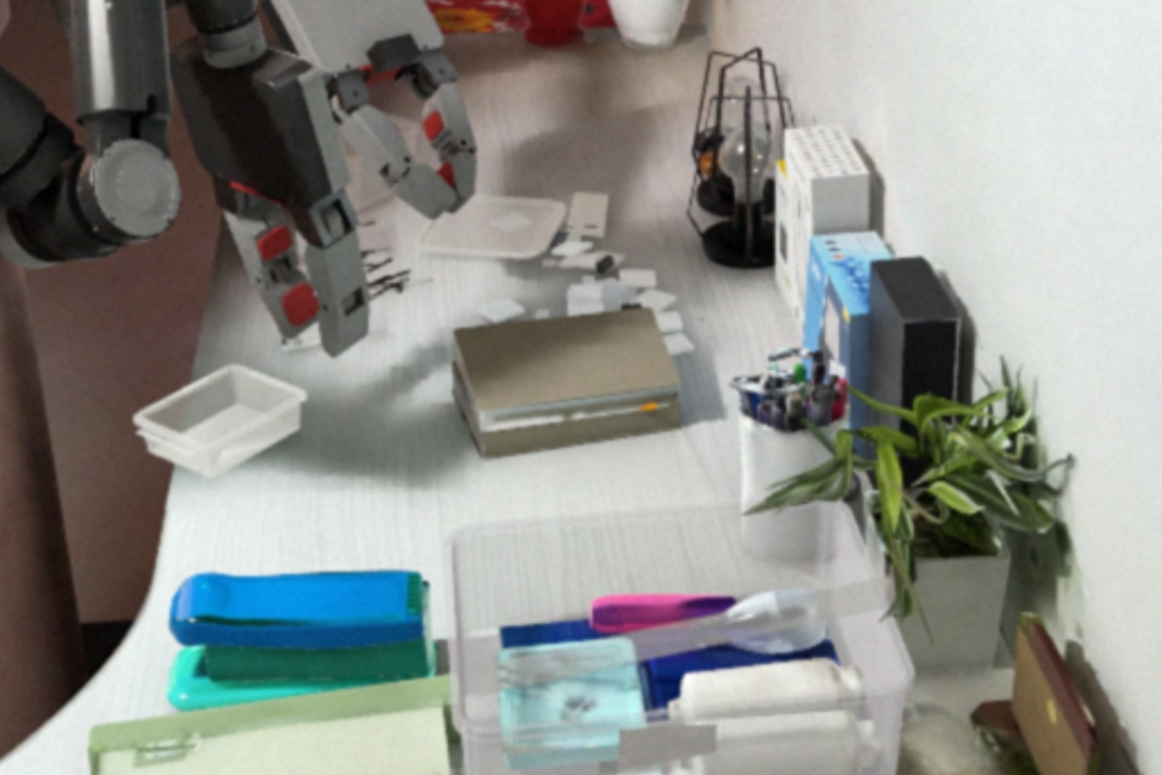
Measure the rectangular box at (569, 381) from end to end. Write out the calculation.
Real size ≈ 20.6 cm
Endpoints: (452, 396), (675, 368)
Size in pixels = √((675 − 452)² + (396 − 368)²) = 225 px
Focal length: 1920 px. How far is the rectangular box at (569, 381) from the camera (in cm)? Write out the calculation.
Distance = focal length × real size ÷ size in pixels = 1920 × 20.6 ÷ 225 = 175.8 cm
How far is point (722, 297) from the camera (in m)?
1.907
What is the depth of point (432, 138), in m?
1.835
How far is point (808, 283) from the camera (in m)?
1.712
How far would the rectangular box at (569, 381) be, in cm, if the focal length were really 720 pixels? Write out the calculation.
Distance = focal length × real size ÷ size in pixels = 720 × 20.6 ÷ 225 = 65.9 cm
